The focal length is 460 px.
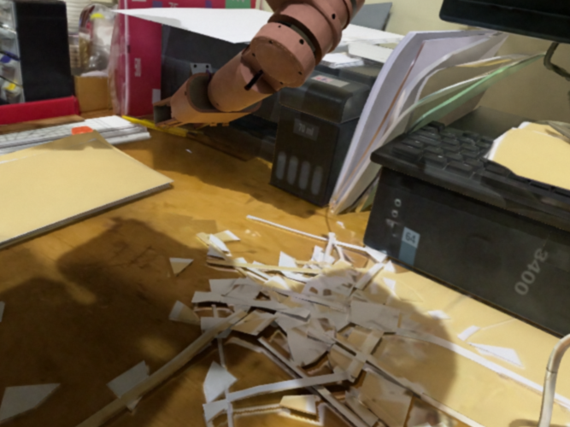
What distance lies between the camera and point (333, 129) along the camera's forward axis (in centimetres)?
51.2

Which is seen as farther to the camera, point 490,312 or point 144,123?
point 144,123

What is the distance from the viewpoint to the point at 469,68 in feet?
1.78

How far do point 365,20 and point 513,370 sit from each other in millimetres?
662

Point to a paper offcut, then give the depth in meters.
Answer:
(17, 404), 0.271 meters

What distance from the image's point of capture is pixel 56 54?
651 millimetres

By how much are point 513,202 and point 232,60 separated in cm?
27.6

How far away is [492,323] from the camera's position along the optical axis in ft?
1.33

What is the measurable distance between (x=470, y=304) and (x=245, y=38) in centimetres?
37.1

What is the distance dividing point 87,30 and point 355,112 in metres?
0.47

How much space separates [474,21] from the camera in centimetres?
53.2

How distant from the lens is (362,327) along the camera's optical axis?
1.200ft

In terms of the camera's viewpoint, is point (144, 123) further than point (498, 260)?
Yes

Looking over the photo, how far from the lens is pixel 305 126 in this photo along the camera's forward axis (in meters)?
0.53

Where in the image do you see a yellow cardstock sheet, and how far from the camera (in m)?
[92,178], 0.512 m

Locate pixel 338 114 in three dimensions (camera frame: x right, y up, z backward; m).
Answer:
(0.058, 0.108, -0.499)

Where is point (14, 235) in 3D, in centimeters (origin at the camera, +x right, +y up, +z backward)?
(-23.8, -1.9, -39.9)

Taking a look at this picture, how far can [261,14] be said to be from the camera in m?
0.76

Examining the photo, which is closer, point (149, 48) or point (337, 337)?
point (337, 337)
